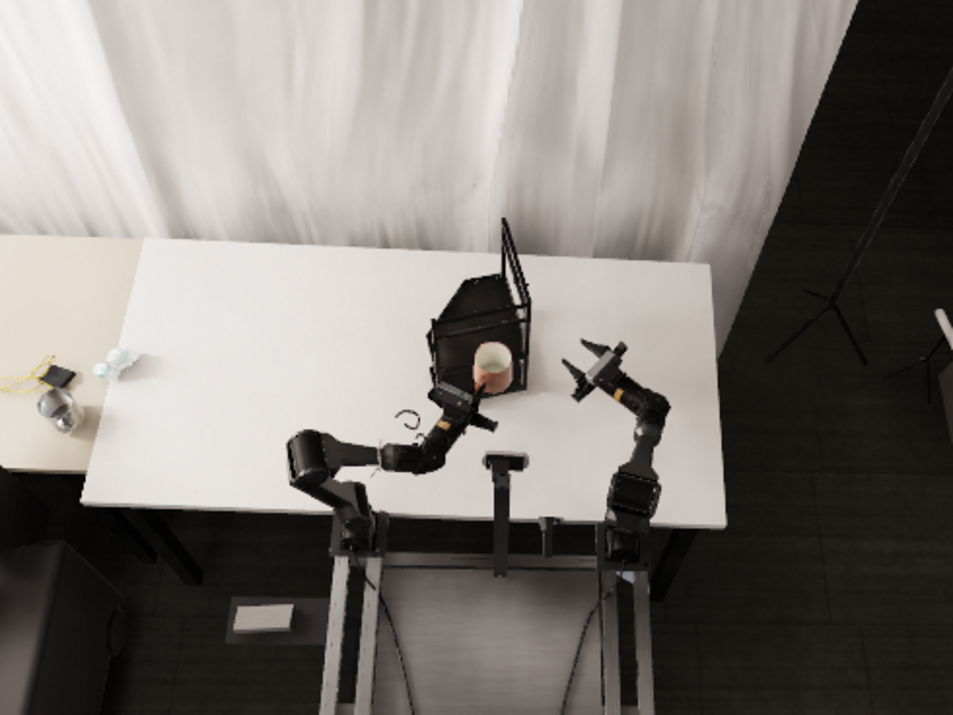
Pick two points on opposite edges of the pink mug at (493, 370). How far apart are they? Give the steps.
Physical size: about 11.0 cm
Endpoints: (493, 342), (493, 392)
Apparent size = 392 - 342 = 50 px
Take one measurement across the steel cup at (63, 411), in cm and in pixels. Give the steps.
Physical size: about 10.9 cm
Endpoints: (44, 392), (79, 427)
Apparent size = sqrt((79 - 44)^2 + (427 - 392)^2) = 49 px
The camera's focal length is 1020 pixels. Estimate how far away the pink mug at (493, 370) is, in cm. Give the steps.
Distance from the camera = focal length * physical size / apparent size = 1020 * 11.0 / 50 = 224.4 cm
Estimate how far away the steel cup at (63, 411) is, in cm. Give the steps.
Distance from the camera = focal length * physical size / apparent size = 1020 * 10.9 / 49 = 226.9 cm
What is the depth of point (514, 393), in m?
2.50
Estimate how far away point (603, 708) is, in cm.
219.1
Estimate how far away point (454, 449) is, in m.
2.42
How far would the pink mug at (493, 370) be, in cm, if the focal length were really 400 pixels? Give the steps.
Distance from the camera = focal length * physical size / apparent size = 400 * 11.0 / 50 = 88.0 cm
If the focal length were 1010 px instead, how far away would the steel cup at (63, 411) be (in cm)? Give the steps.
Distance from the camera = focal length * physical size / apparent size = 1010 * 10.9 / 49 = 224.7 cm
